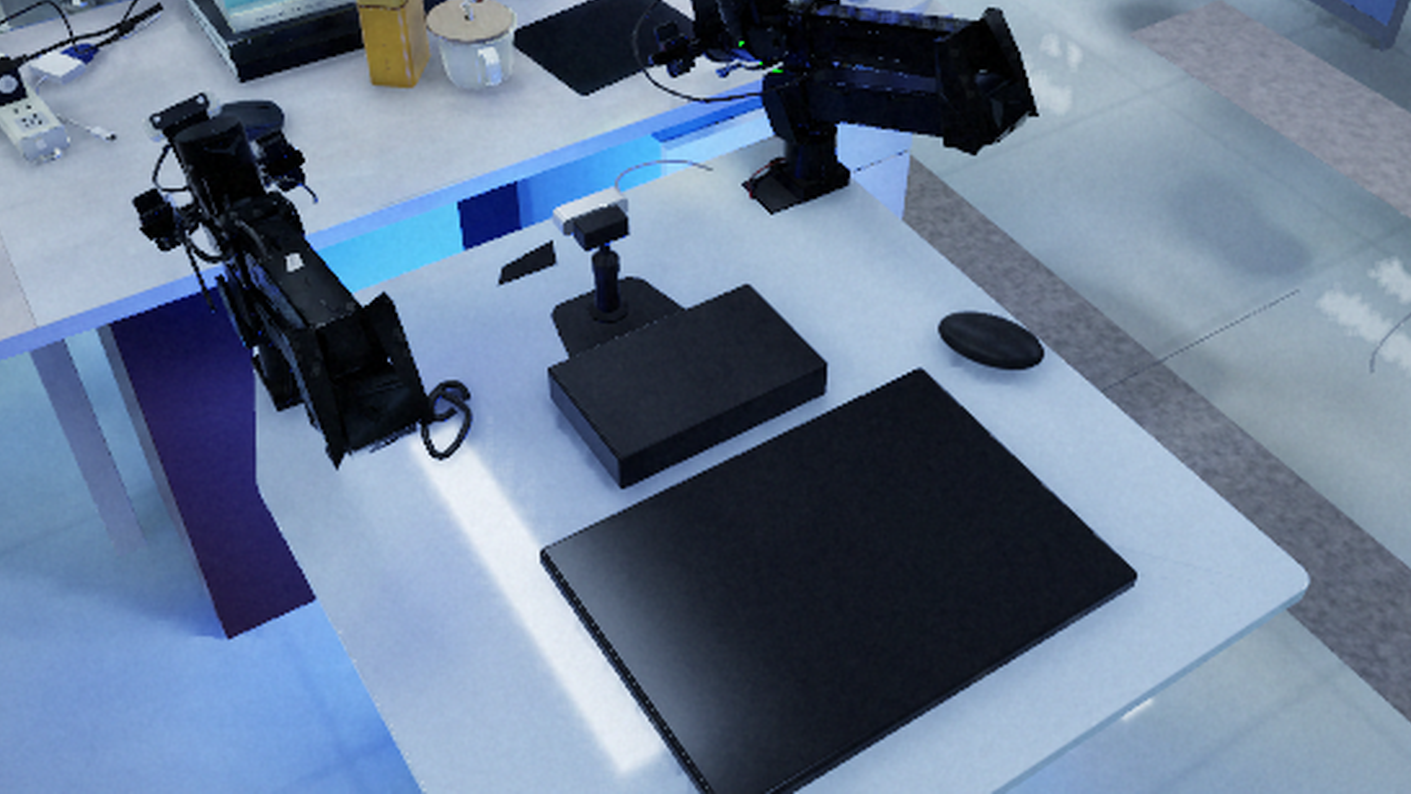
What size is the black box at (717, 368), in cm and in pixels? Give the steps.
Physical span ≈ 23.4 cm
Opposite edges: (576, 432), (798, 333)
Span in pixels = sqrt((798 - 576)^2 + (432 - 333)^2) = 243 px
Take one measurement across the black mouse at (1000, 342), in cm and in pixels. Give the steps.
Physical span ≈ 10.6 cm
Opposite edges: (938, 327), (1043, 353)
Span in pixels = sqrt((1043 - 938)^2 + (353 - 327)^2) = 108 px
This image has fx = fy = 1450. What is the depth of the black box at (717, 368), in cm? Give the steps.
Depth = focal length * physical span / span in pixels = 1450 * 23.4 / 243 = 139.6 cm
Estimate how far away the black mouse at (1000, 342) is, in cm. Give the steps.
Depth = focal length * physical span / span in pixels = 1450 * 10.6 / 108 = 142.3 cm
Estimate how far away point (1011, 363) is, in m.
1.416
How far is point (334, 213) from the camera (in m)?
1.597
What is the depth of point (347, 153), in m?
1.677
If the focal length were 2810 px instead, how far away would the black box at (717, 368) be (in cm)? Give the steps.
Depth = focal length * physical span / span in pixels = 2810 * 23.4 / 243 = 270.6 cm
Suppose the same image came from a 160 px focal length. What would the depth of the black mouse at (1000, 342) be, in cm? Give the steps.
Depth = focal length * physical span / span in pixels = 160 * 10.6 / 108 = 15.7 cm
